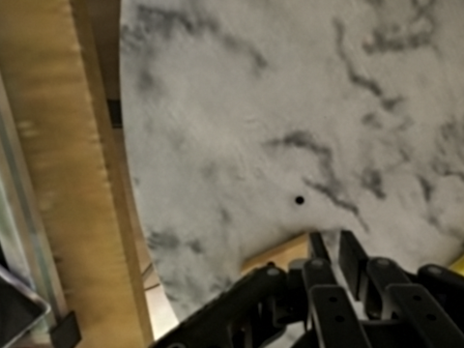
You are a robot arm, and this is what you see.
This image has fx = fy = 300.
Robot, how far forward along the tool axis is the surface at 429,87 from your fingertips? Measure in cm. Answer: roughly 9.4 cm
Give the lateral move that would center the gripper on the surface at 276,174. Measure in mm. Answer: left 29 mm
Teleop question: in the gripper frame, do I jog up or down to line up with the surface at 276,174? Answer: up
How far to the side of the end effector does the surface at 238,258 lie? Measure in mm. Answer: left 64 mm
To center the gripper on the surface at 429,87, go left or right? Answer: right
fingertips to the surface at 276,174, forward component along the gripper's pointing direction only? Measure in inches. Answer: roughly 3.6 in
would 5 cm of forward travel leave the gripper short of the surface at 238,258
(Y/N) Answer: Y
